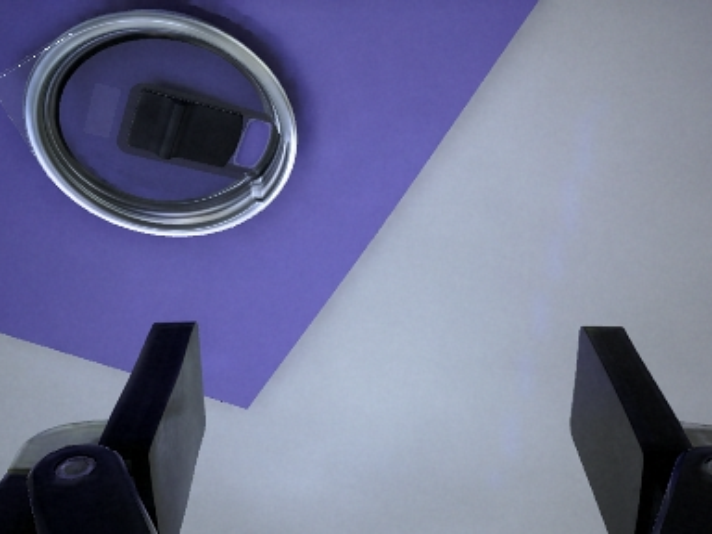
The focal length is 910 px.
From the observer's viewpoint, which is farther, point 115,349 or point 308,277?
point 115,349

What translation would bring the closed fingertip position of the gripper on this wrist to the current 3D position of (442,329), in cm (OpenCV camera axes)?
(3.0, 1.0, 21.2)

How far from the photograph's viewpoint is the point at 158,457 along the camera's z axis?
122 millimetres

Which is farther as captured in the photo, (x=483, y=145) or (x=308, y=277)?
(x=308, y=277)

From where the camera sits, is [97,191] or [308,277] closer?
[97,191]

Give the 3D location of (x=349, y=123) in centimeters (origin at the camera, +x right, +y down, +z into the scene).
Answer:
(-0.2, -4.7, 29.9)

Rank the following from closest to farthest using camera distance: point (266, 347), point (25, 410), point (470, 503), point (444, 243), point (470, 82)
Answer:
point (470, 82)
point (444, 243)
point (266, 347)
point (25, 410)
point (470, 503)

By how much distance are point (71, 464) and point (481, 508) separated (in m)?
0.39

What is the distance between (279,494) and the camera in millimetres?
457

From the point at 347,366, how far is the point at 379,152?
116 mm

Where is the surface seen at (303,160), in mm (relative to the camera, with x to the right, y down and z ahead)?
(-18, -36, 309)

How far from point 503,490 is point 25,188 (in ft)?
0.90

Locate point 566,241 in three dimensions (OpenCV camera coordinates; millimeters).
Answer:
(79, -9, 340)

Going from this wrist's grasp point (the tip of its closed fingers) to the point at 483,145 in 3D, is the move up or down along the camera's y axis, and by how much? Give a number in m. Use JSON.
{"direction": "up", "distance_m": 0.057}

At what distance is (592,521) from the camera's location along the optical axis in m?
0.48

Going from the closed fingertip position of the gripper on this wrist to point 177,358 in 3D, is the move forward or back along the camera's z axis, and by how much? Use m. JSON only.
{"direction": "back", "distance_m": 0.021}

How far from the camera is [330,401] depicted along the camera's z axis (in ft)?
1.33

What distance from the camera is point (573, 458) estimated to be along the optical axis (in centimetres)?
43.8

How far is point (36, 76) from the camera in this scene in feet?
0.89

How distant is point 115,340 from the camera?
37.2cm

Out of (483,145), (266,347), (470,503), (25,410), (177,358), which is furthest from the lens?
(470,503)

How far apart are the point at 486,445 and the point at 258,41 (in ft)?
0.77

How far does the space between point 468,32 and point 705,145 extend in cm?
9.6

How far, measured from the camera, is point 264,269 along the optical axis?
34.5 centimetres

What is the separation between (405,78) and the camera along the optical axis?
0.29m

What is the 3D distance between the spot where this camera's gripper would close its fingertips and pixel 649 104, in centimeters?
17.9

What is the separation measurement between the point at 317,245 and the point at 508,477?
182mm
